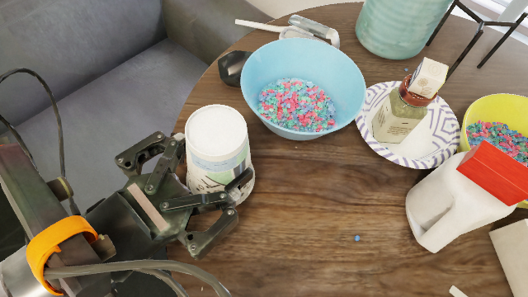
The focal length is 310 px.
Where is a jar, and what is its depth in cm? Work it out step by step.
Position in the image: (402, 117)
Endpoints: (379, 108), (412, 130)
Size in pixels = √((412 − 379)² + (130 − 108)²) = 40 px
Real size ≈ 5.4 cm
Depth = focal length × real size ÷ size in pixels = 310 × 5.4 ÷ 40 = 41.9 cm
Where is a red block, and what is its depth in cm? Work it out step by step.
Position in the image: (513, 189)
Endpoints: (486, 191), (510, 156)
Size in pixels = √((510 − 486)² + (191 − 156)²) = 42 px
Real size ≈ 4.1 cm
Depth = focal length × real size ÷ size in pixels = 310 × 4.1 ÷ 42 = 30.3 cm
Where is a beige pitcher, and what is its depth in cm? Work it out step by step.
Position in the image: (457, 205)
Endpoints: (415, 237), (479, 186)
Size in pixels = √((479 − 415)² + (237 − 186)²) = 82 px
Real size ≈ 9.3 cm
Depth = focal length × real size ÷ size in pixels = 310 × 9.3 ÷ 82 = 35.2 cm
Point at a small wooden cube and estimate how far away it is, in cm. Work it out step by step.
Position in the image: (434, 71)
Endpoints: (421, 95), (435, 61)
Size in pixels = √((435 − 421)² + (95 − 61)²) = 37 px
Real size ≈ 4.1 cm
Depth = focal length × real size ÷ size in pixels = 310 × 4.1 ÷ 37 = 34.4 cm
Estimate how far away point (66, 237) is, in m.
0.201
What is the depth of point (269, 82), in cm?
49.4
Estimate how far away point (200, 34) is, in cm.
128.6
